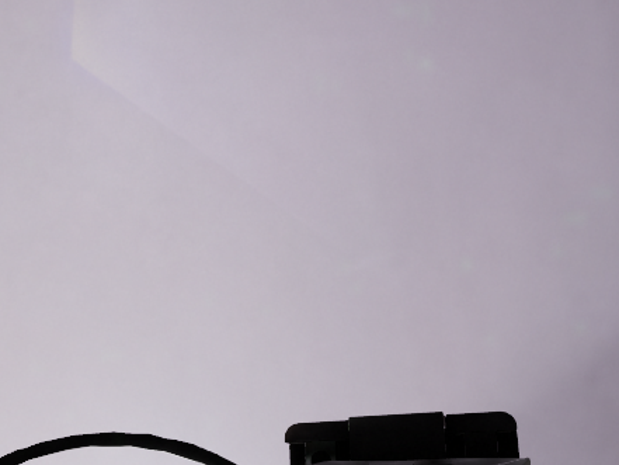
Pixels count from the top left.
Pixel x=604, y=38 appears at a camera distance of 78.9 cm.
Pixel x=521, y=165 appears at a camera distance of 78.5 cm.
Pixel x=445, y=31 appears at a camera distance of 81.8 cm.
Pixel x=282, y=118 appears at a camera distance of 83.4 cm.
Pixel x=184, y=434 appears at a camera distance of 80.2 cm.
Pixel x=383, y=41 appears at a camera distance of 82.7 cm.
